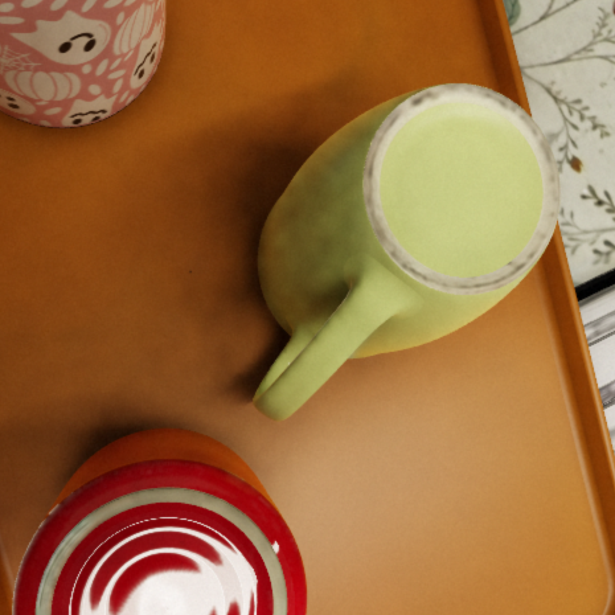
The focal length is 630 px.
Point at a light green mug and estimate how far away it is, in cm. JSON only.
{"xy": [409, 181], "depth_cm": 16.9}
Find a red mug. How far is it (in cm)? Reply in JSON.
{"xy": [103, 578], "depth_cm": 17.4}
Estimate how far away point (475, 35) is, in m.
0.282
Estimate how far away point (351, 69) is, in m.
0.273
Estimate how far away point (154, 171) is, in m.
0.260
